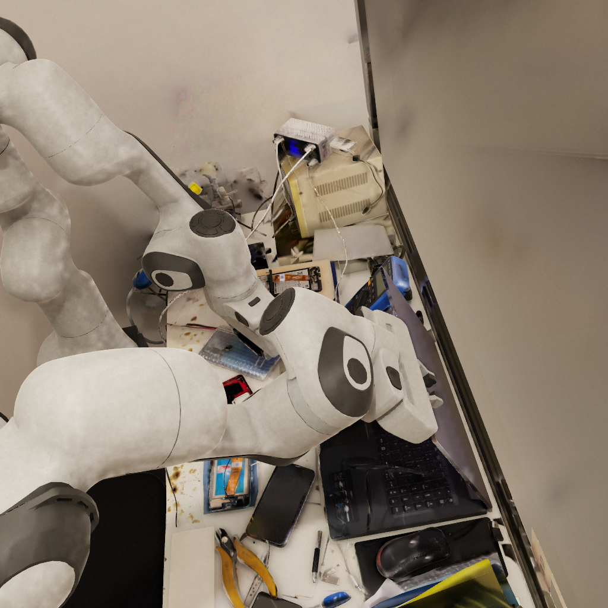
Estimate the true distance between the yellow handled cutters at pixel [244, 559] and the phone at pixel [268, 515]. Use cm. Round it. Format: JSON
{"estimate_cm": 8}
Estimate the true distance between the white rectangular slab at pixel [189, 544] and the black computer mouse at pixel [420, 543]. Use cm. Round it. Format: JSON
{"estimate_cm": 38}
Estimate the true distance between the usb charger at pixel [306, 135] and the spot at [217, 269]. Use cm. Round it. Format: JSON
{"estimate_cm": 50}
